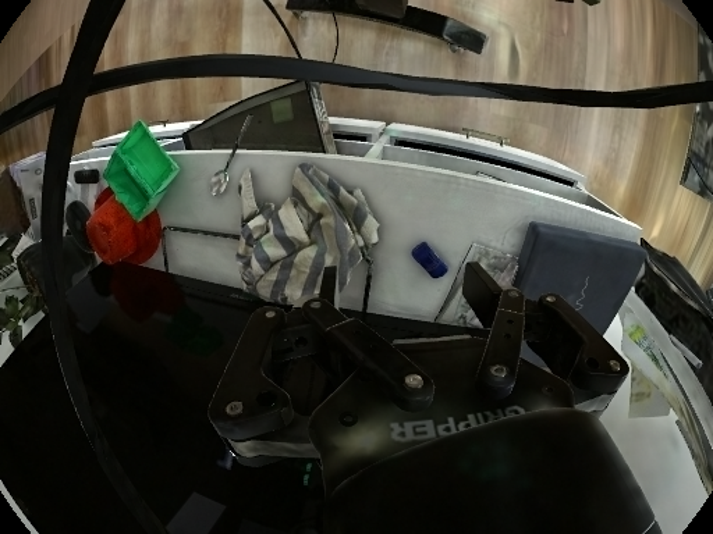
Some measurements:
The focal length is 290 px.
closer: the green box at pixel (149, 164) or the spot at pixel (422, 498): the spot at pixel (422, 498)
closer: the spot at pixel (103, 189) or the bag at pixel (639, 352): the bag at pixel (639, 352)
camera depth of the spot at pixel (177, 305): 47.9 cm
real distance the bag at pixel (639, 352) to the green box at pixel (149, 164): 108.1 cm
camera-to-flat rectangular package at pixel (485, 252) distance: 44.4 cm
lens-to-striped cloth at pixel (287, 255) distance: 44.2 cm
estimated depth of the spoon at pixel (217, 188): 46.4 cm
the spot at pixel (265, 296) z distance from camera: 48.9 cm
